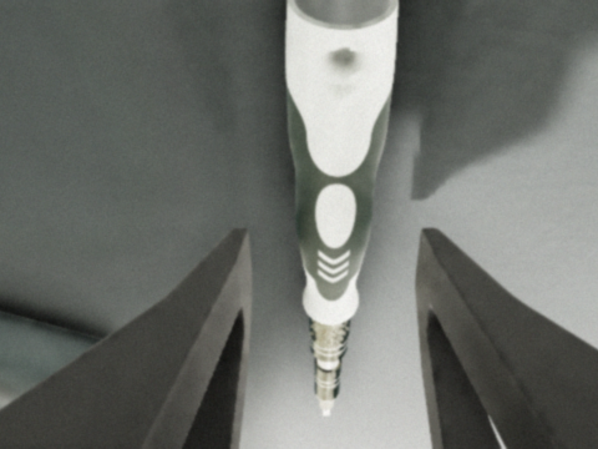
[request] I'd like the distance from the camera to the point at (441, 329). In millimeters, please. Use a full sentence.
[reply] The distance from the camera to the point at (441, 329) is 114 mm.
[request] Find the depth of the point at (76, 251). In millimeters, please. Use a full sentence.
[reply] The distance between the lens and the point at (76, 251) is 149 mm.
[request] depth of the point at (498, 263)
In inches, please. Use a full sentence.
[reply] The point at (498, 263) has a depth from the camera of 5.9 in.
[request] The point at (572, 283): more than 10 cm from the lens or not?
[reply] Yep.
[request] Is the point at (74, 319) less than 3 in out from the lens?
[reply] Nope.
